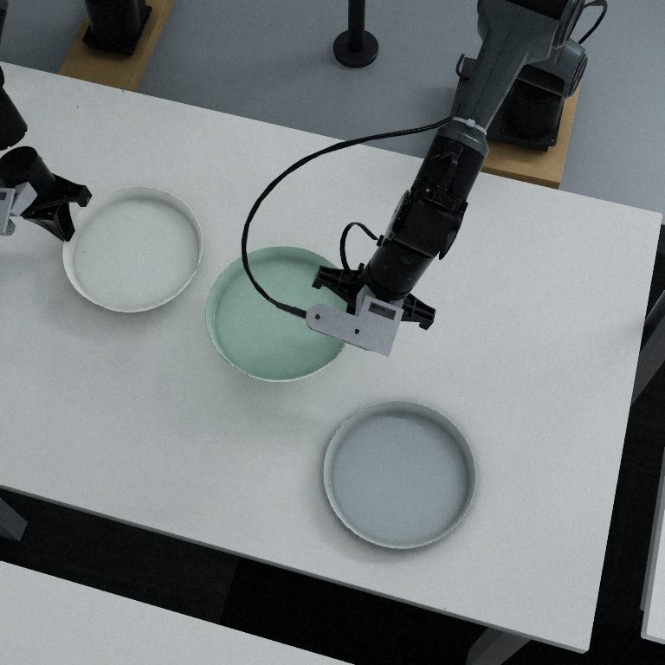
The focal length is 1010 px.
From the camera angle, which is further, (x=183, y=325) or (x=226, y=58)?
(x=226, y=58)

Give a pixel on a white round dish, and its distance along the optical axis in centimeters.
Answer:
(120, 248), 134.4 centimeters

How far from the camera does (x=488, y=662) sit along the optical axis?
1672 millimetres

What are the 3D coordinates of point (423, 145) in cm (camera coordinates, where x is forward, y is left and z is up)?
(148.1, -13.4, 27.3)

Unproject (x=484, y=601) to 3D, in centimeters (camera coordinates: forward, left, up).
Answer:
(117.3, -17.6, -31.1)

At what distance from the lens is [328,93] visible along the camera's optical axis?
1521mm

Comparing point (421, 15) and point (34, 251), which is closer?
point (34, 251)

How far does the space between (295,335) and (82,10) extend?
708mm

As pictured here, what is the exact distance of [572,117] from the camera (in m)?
1.467

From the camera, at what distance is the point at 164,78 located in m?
1.535

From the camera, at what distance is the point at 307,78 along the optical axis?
1.533 m

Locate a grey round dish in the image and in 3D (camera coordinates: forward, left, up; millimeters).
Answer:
[431, 474], at (1234, -121, -173)

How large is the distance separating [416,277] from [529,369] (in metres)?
0.288

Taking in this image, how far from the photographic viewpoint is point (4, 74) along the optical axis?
1.495 meters

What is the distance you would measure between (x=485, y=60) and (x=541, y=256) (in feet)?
1.334

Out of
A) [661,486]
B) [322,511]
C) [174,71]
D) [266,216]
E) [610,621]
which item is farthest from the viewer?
[610,621]

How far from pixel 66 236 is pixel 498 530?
26.16 inches

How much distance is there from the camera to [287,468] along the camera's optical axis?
1.240 meters

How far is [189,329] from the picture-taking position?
1.320 meters
